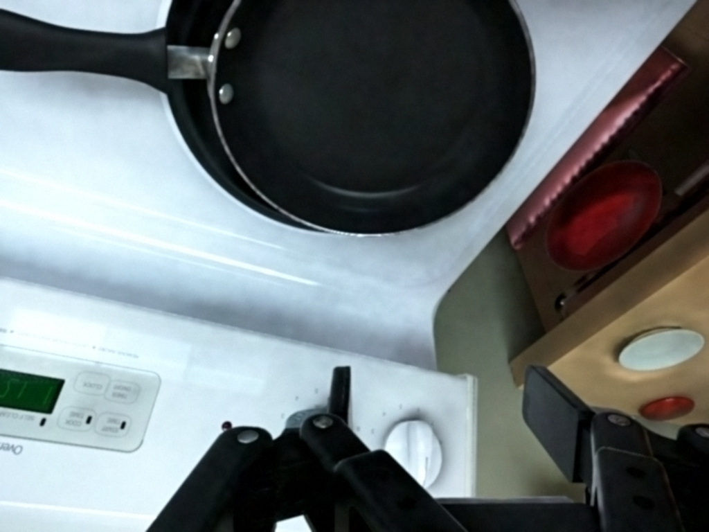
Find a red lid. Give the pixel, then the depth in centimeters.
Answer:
[658,412], 67.0 centimeters

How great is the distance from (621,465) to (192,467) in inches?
10.70

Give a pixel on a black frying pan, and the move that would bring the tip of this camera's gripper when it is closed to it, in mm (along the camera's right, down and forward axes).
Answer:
(287, 93), offset (-77, -166, 137)

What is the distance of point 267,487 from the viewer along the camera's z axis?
10.2 cm

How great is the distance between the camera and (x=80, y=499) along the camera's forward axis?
259mm

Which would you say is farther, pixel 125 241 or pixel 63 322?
pixel 125 241

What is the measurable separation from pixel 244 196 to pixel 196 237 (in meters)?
0.074

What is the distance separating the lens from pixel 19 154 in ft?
1.159

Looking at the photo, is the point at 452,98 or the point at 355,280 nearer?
the point at 452,98

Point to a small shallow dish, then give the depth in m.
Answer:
[676, 346], 0.545 m

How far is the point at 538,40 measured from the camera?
0.934 feet

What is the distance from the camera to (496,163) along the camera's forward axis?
0.307 meters

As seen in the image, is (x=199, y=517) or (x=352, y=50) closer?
(x=199, y=517)

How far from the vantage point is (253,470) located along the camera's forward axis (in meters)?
0.096

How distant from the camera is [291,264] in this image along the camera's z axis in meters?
0.437

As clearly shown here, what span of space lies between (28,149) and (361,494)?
40.5 cm

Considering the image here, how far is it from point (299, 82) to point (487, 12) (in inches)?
4.95

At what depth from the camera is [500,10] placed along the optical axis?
24.2cm

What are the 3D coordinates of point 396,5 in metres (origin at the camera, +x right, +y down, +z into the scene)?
(0.025, -0.158, 0.258)

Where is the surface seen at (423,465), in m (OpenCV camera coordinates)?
(0.050, 0.144, 0.309)
